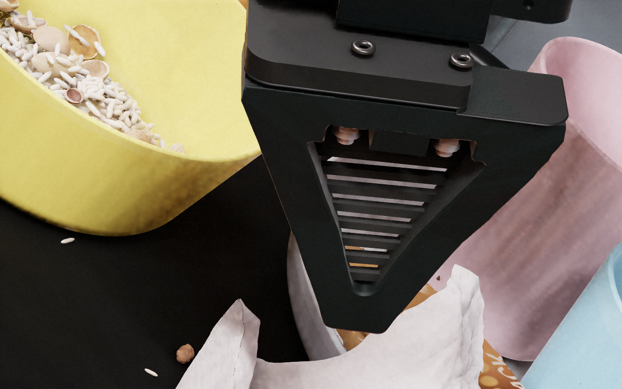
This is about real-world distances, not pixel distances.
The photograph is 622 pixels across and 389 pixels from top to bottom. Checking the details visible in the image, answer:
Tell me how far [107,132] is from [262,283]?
0.330 ft

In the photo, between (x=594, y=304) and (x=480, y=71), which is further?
(x=594, y=304)

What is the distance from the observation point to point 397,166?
79.7cm

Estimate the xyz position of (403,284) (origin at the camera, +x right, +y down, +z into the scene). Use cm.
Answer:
(2.0, 2.0, 53.5)

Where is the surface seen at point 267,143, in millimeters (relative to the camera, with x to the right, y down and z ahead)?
(-9, -10, 500)

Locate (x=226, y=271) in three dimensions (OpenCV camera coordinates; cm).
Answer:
(-2.5, 2.3, 72.2)

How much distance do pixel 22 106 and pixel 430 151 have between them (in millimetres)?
168

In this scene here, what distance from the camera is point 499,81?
502mm

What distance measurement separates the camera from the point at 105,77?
28.57 inches

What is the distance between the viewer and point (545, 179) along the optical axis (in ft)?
2.395

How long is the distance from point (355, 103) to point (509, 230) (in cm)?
26.0

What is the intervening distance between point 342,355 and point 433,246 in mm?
117

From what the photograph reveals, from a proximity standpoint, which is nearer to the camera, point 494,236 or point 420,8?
point 420,8

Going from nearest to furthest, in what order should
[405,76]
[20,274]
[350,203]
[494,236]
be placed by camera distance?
[405,76], [350,203], [20,274], [494,236]

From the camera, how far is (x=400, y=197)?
524mm

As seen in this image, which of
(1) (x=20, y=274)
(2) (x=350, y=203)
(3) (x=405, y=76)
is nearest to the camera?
(3) (x=405, y=76)

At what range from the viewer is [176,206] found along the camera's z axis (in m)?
0.688

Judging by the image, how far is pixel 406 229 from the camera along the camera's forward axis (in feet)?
1.737

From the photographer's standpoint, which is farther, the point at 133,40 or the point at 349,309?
the point at 133,40

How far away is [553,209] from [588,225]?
0.46 inches

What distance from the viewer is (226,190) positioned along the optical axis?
0.755 m

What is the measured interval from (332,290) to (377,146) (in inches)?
1.95

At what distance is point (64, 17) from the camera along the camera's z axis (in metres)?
0.752
